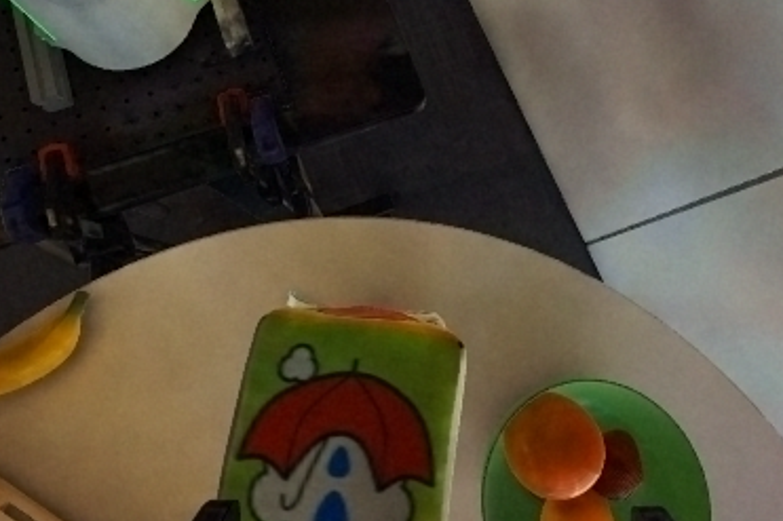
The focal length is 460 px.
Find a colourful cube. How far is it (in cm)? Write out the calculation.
Position in the image: (340, 475)
Edges: (232, 417), (455, 444)
Apparent span = sqrt((455 - 232)**2 + (444 - 417)**2) = 225 px
Physical span ~ 8.0 cm
Distance from the camera = focal length * physical span / apparent span = 460 * 8.0 / 225 = 16.4 cm
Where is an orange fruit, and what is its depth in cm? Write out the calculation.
Position in the image: (573, 444)
Edges: (519, 478), (592, 417)
Apparent span = sqrt((592 - 519)**2 + (478 - 417)**2) = 95 px
Physical span ~ 6.7 cm
Distance from the camera = focal length * physical span / apparent span = 460 * 6.7 / 95 = 32.4 cm
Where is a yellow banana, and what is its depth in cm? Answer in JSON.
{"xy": [7, 372], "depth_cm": 34.6}
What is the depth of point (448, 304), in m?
0.41
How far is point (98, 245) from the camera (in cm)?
50.0
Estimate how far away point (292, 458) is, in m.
0.16
